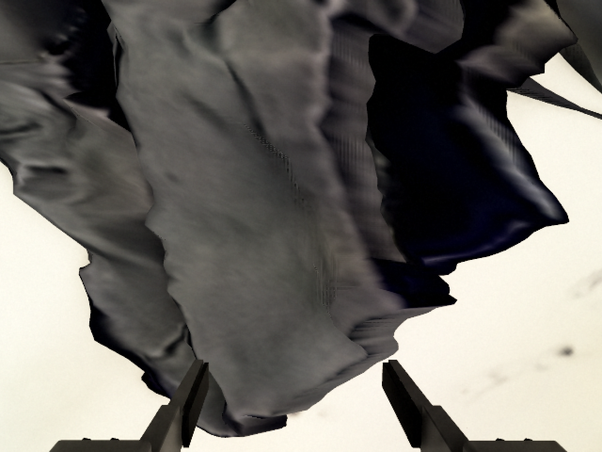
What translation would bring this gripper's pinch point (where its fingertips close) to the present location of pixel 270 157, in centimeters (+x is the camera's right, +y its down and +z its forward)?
(-1.8, -11.5, 7.8)

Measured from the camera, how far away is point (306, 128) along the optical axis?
242mm

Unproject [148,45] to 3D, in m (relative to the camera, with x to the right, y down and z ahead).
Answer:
(-0.088, -0.103, 0.229)

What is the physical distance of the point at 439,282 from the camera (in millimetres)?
313

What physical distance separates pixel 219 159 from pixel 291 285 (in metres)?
0.118

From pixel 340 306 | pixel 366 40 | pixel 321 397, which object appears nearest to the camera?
pixel 366 40

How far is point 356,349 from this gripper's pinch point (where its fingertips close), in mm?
138

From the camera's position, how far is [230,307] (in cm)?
32.3

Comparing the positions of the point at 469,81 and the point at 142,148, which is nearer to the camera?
the point at 469,81

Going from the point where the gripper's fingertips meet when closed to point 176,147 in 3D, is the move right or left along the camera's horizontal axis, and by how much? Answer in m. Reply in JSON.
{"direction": "left", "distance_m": 0.079}

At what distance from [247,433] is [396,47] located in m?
0.287

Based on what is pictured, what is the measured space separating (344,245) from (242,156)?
9.1cm

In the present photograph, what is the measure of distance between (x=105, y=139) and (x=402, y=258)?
0.773 ft

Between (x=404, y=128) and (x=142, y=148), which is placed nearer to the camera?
(x=404, y=128)

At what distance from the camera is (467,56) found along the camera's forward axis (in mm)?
216

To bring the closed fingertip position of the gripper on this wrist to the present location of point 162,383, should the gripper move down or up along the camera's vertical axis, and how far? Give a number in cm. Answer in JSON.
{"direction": "down", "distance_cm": 5.9}

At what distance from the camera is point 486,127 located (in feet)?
0.825

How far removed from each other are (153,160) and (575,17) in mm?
285

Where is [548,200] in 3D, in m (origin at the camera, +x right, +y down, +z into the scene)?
(0.181, -0.019, 0.309)

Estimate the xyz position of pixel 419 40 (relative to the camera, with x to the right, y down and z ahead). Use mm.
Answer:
(63, -98, 219)

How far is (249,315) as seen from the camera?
325mm

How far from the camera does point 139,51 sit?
0.232 metres

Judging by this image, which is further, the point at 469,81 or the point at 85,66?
the point at 85,66

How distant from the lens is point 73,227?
296mm

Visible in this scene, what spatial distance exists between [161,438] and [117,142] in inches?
9.07

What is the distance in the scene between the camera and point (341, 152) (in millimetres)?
258

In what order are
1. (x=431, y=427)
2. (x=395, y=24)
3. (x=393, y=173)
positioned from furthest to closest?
(x=393, y=173)
(x=395, y=24)
(x=431, y=427)
